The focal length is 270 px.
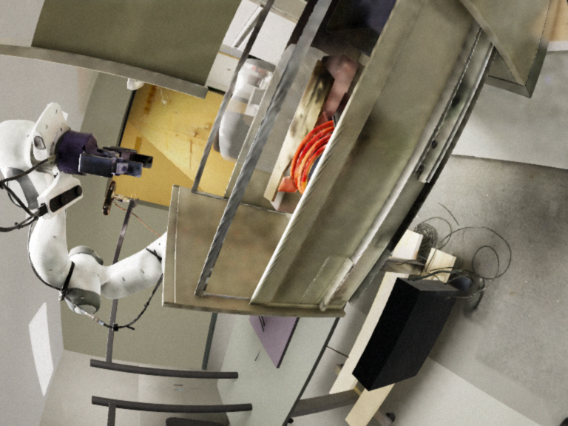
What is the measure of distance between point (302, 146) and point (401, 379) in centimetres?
117.8

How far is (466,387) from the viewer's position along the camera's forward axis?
92.2 cm

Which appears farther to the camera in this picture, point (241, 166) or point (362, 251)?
point (241, 166)

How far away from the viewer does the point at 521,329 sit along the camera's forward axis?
79.0cm

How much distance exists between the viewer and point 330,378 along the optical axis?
1.770 m

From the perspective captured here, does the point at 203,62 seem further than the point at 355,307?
No

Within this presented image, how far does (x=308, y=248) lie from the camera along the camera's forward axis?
351 mm

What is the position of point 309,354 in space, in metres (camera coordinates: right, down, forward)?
(0.074, 0.413, 0.725)

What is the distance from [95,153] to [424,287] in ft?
3.540

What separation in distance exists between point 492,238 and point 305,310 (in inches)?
44.93

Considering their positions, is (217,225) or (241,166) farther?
(241,166)

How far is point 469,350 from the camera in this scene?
98.6cm

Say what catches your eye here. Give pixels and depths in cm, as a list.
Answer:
- beige filing cabinet (349,191): 32.3 cm
- gold rectangular packet (319,83): 44.5 cm

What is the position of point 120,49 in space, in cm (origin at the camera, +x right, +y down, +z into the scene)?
(-13.6, -13.6, 17.0)

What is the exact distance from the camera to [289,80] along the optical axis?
238 millimetres

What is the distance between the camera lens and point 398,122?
0.291m

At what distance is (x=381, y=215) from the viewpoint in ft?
1.148

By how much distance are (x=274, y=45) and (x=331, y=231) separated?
3.141ft
